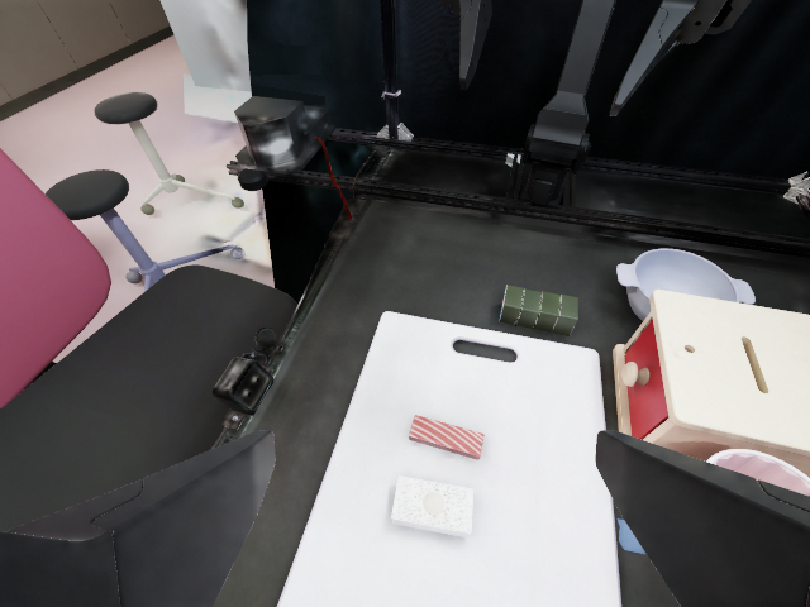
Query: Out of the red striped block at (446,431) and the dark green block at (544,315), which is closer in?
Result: The red striped block
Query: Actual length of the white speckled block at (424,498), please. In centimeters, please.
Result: 7.0 cm
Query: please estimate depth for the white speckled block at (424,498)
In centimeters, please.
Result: 34.9 cm
